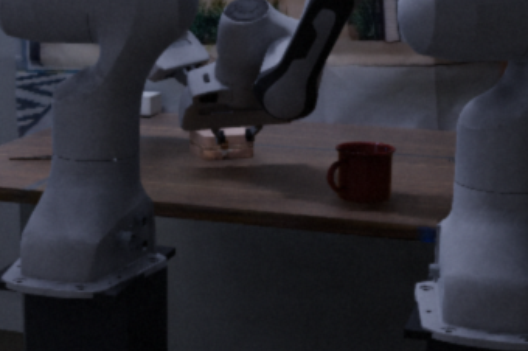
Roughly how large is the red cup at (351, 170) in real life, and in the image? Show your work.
Real size ≈ 9.9 cm
Endpoints: (329, 168), (391, 175)
Size in the image = sqrt((391 - 329)^2 + (175 - 168)^2) = 62 px
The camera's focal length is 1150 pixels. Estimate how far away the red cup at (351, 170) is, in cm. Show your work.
Distance from the camera = focal length * real size / size in the image = 1150 * 9.9 / 62 = 183.6 cm
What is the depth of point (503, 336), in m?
1.19
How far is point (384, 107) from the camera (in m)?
2.38
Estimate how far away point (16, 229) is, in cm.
357.5
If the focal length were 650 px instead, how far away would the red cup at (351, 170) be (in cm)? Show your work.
Distance from the camera = focal length * real size / size in the image = 650 * 9.9 / 62 = 103.8 cm
